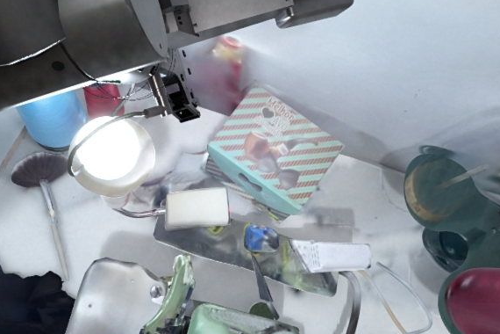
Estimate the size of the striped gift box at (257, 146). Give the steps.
Real span ≈ 12.9 cm
Opposite edges: (224, 123), (316, 187)
Span in pixels = sqrt((316 - 224)^2 + (187 - 123)^2) = 112 px
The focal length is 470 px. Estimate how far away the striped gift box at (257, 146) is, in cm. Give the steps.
Depth = focal length * real span / span in pixels = 470 * 12.9 / 112 = 54.1 cm
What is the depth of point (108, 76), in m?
0.19
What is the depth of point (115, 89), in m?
0.56
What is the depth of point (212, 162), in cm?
58.8
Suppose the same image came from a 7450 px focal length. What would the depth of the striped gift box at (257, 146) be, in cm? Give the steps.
Depth = focal length * real span / span in pixels = 7450 * 12.9 / 112 = 858.1 cm
